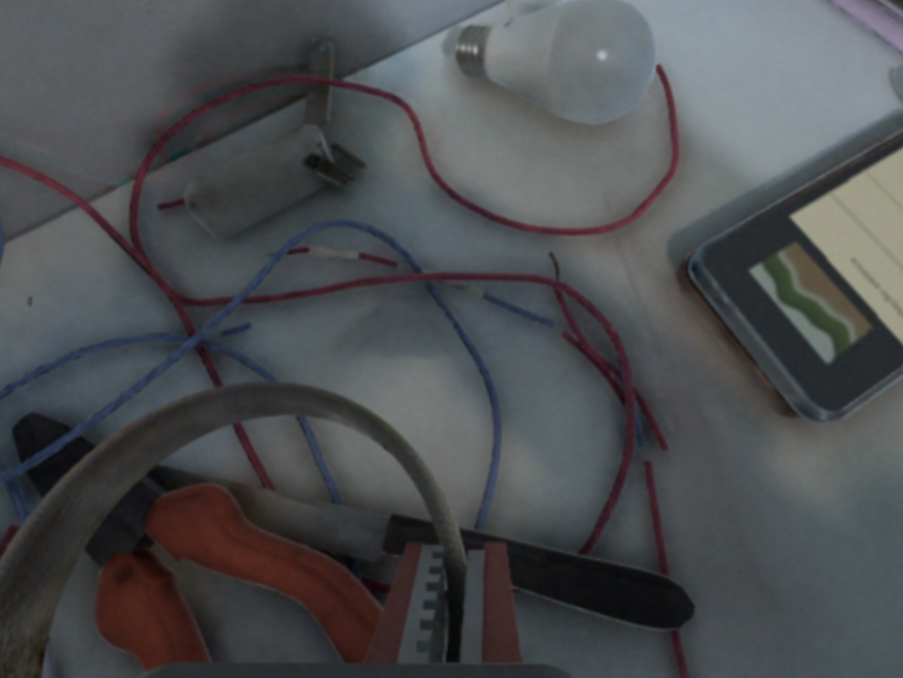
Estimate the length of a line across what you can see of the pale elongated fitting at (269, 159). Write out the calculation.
True size ≈ 6.2 cm
Edges: (184, 196), (322, 137)
Size in the image = √((322 - 184)² + (196 - 137)²) = 150 px
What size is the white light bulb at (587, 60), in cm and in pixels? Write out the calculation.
True size ≈ 7.5 cm
Edges: (499, 83), (655, 43)
Size in the image = √((655 - 499)² + (83 - 43)²) = 161 px
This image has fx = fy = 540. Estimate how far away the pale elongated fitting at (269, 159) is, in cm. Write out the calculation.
Depth = focal length · true size / size in the image = 540 · 6.2 / 150 = 22.3 cm
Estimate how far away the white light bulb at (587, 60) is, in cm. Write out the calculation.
Depth = focal length · true size / size in the image = 540 · 7.5 / 161 = 25.2 cm
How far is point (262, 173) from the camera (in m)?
0.229
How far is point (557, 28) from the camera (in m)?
0.234
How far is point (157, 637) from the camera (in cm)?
16.9
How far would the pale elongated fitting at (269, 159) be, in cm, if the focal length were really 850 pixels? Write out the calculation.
Depth = focal length · true size / size in the image = 850 · 6.2 / 150 = 35.1 cm
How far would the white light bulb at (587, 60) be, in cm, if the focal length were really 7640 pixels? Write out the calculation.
Depth = focal length · true size / size in the image = 7640 · 7.5 / 161 = 355.9 cm
